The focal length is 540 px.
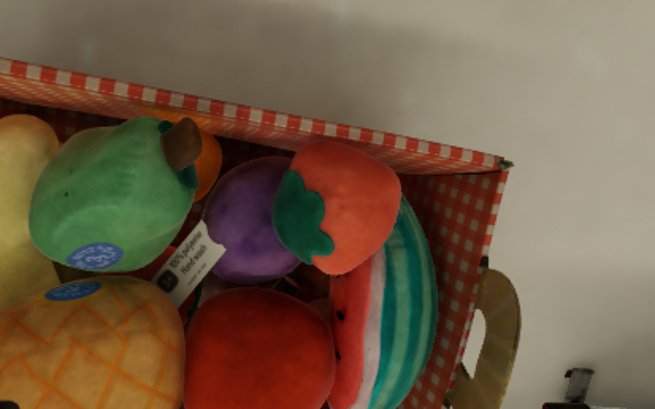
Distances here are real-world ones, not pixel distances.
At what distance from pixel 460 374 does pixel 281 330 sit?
0.311ft

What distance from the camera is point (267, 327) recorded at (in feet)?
0.800

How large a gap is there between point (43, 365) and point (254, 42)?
0.199m

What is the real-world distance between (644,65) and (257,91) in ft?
0.829

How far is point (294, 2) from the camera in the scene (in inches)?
12.18

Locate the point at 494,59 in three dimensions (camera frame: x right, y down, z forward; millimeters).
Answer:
(104, -90, 336)

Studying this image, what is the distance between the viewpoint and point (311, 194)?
0.708 feet

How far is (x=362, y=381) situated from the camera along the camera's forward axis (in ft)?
0.849

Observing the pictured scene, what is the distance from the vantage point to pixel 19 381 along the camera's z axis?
7.98 inches

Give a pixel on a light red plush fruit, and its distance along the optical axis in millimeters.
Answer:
(363, 194), 214 millimeters

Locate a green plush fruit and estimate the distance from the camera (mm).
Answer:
[103, 170], 202 mm

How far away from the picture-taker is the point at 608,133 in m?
0.360

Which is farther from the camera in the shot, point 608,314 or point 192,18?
point 608,314

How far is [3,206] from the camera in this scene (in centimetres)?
24.0

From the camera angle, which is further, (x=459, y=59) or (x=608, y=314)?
(x=608, y=314)

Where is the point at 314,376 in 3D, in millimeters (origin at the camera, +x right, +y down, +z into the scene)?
(-6, 80, 248)

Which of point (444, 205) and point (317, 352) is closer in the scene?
point (317, 352)

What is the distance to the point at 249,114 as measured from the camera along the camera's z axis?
0.222 meters

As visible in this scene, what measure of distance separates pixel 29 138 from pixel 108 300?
0.278 feet
